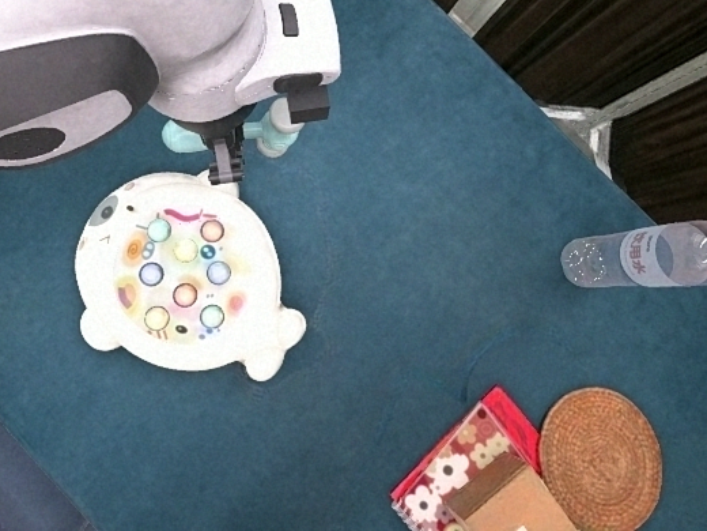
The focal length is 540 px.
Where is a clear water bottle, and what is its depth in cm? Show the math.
Position in the image: (662, 248)
Edges: (647, 227), (649, 287)
Span in the image = sqrt((649 - 647)^2 + (287 - 227)^2) = 60 px
Actual span: about 6.0 cm
Distance = focal length * actual span / span in the image = 540 * 6.0 / 60 = 54.0 cm
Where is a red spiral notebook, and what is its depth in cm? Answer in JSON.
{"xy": [449, 460], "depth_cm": 59.7}
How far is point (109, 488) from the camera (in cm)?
56.0
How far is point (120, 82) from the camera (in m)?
0.223
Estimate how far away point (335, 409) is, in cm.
60.2
